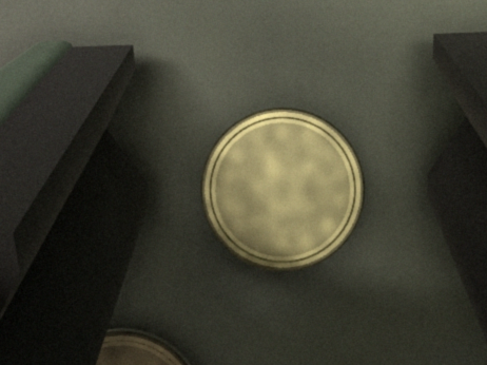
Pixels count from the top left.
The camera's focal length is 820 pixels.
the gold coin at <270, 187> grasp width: 1 inch
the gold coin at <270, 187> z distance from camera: 4 inches
